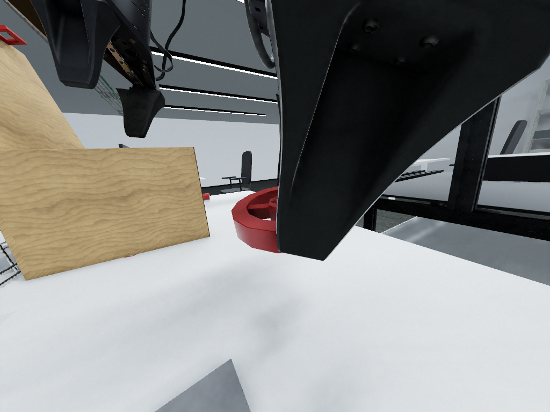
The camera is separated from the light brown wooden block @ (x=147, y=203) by 21.1cm.
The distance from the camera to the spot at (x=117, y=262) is 20.1cm.
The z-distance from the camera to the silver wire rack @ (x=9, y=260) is 18.6cm.
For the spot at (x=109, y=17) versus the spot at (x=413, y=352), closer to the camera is the spot at (x=413, y=352).
